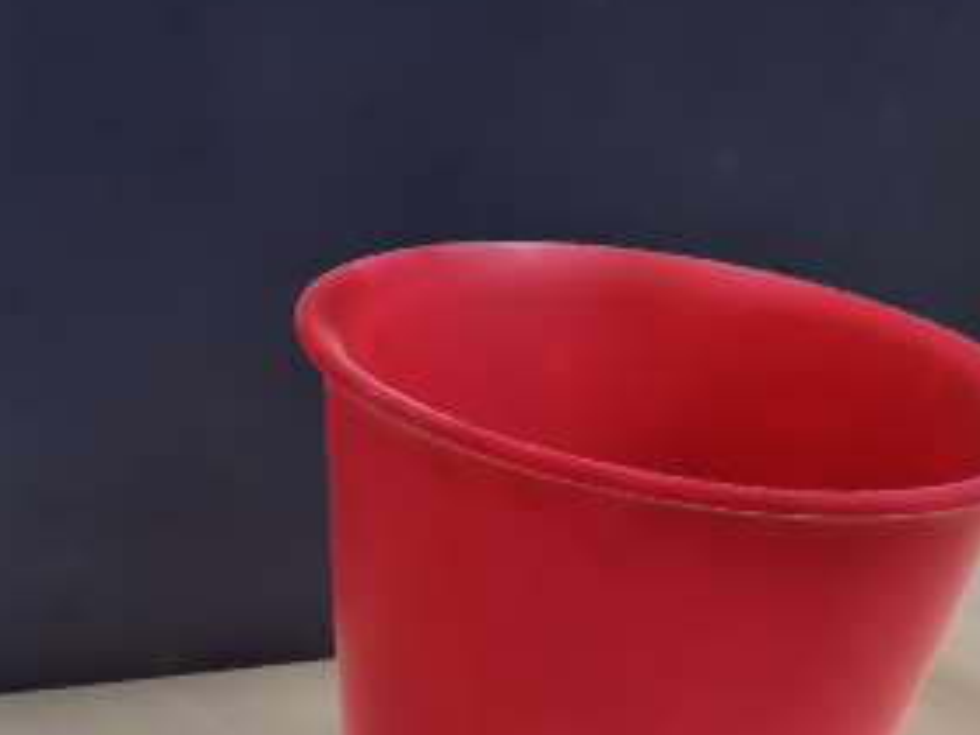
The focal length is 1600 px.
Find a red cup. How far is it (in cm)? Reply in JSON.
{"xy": [782, 481], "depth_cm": 19.8}
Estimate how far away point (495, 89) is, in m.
0.23
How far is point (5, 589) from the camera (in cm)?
23.5
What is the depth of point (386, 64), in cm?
22.2
